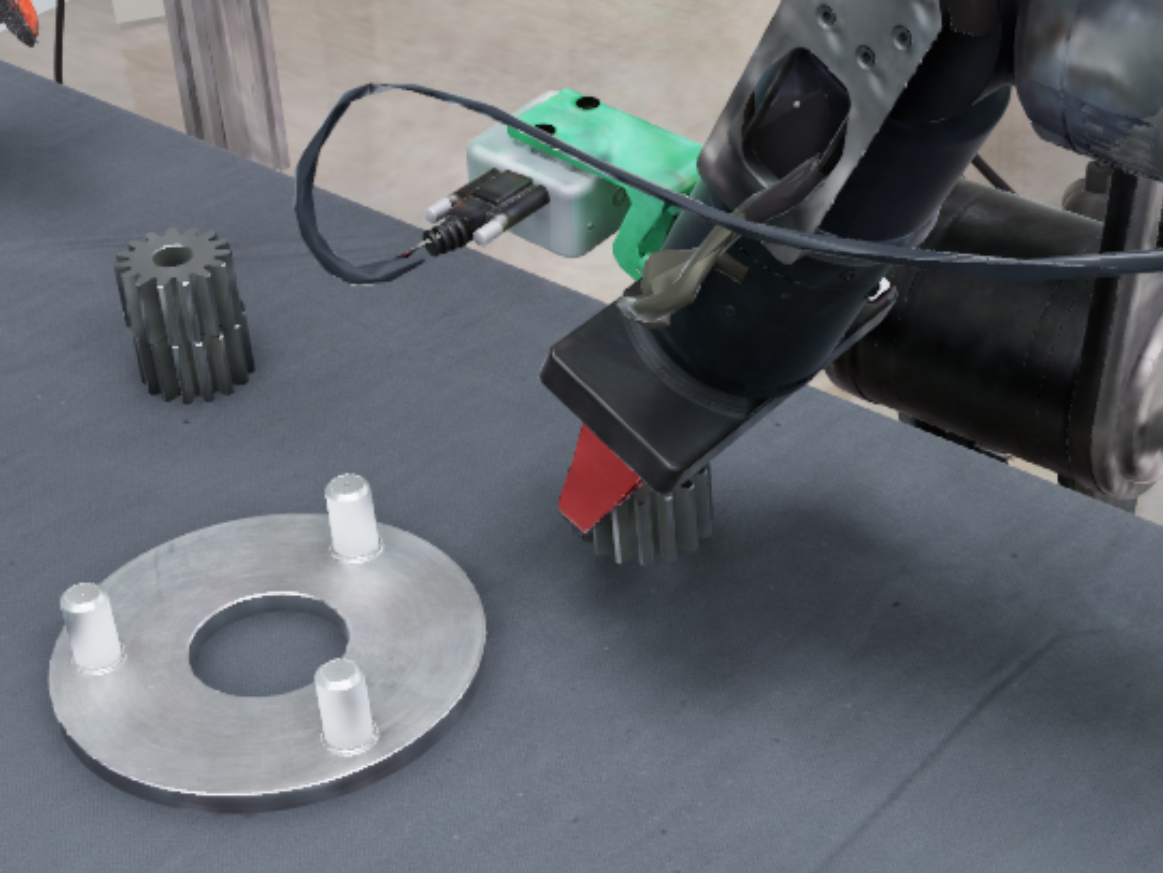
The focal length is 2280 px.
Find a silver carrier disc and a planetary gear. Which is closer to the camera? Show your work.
Silver carrier disc: at (246, 751), depth ≈ 67.9 cm
Planetary gear: at (173, 302), depth ≈ 81.5 cm
Compare the depths: 67.9 < 81.5
Answer: silver carrier disc
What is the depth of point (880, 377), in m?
1.161
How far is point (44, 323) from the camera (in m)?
0.889
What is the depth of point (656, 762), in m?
0.679
